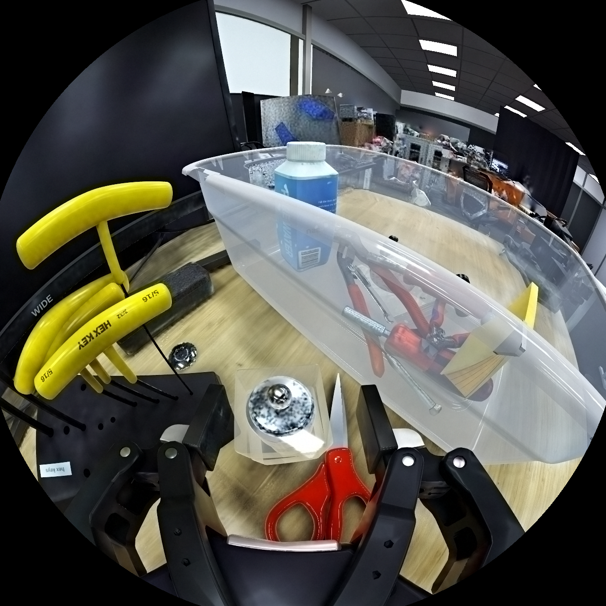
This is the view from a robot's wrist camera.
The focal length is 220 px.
<question>The shiny silver disc at (x=178, y=358) is how far from the camera? Round it.</question>
<answer>About 0.18 meters</answer>
<question>Taking the yellow hex key at (x=142, y=312) as the reference, how far behind it is the scissors at (x=341, y=468) in depth? Round it.</question>
<answer>About 0.04 meters</answer>
<question>From where this photo was taken, how far away is point (x=118, y=169)? Round it.</question>
<answer>About 0.16 meters</answer>
<question>Distance from camera: which is greater, point (x=190, y=304) or point (x=80, y=362)?</question>
<answer>Point (x=190, y=304)</answer>
<question>Point (x=353, y=129) is how far from the camera? Round it.</question>
<answer>About 1.39 meters</answer>
<question>Tell me the distance from the viewpoint to point (x=188, y=435). Round it.</question>
<answer>About 0.06 meters</answer>
<question>Can you tell if point (x=123, y=362) is more than 0.041 meters away from the camera? (yes/no)</question>
<answer>Yes</answer>
<question>How far is point (x=102, y=378) from where the picture was taken? Round it.</question>
<answer>About 0.08 meters</answer>
